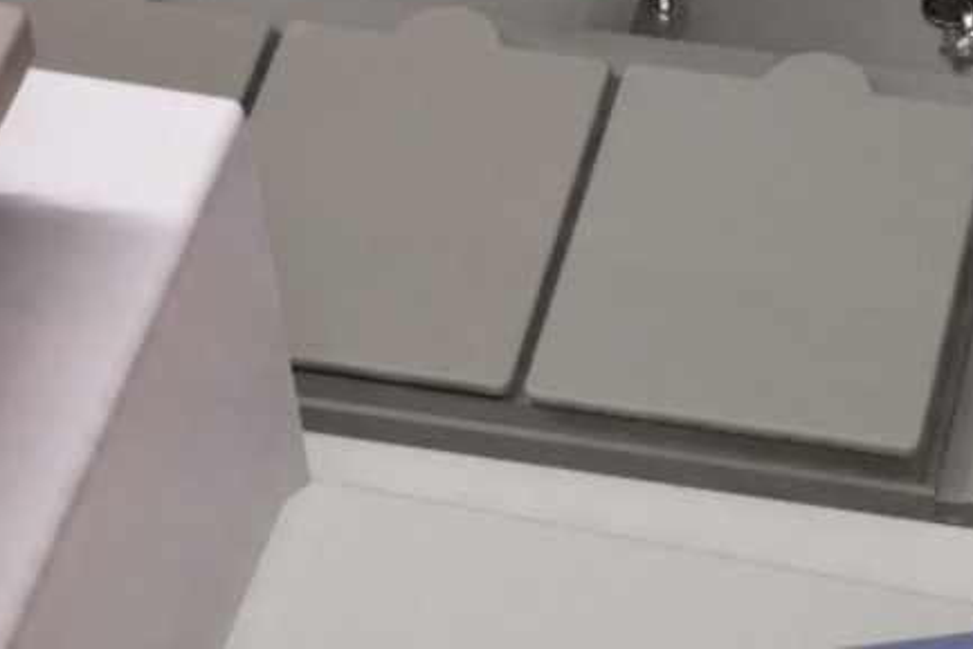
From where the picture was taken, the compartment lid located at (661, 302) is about 16 inches away.
